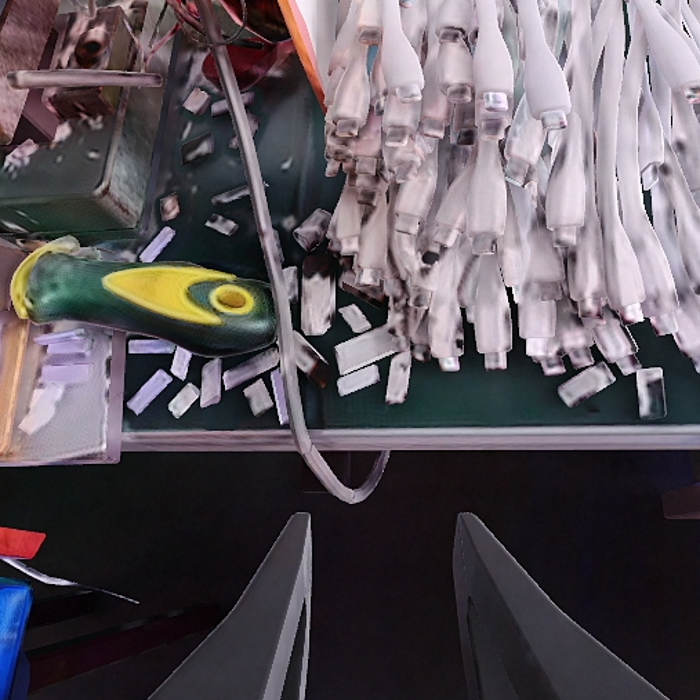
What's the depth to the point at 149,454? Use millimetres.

1071

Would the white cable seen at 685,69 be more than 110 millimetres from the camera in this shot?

yes

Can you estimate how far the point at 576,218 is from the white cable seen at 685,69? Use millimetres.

64

